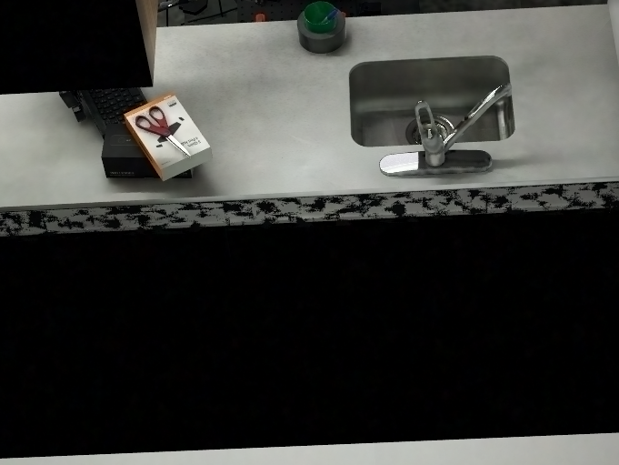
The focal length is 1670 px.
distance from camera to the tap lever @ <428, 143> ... 12.2 ft
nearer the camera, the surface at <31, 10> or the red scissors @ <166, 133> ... The surface at <31, 10>
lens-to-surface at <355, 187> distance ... 12.4 ft
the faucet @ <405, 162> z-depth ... 12.4 ft
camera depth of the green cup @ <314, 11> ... 13.3 ft
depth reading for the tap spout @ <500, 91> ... 12.2 ft
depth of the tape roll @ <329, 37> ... 13.1 ft
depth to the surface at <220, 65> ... 13.2 ft
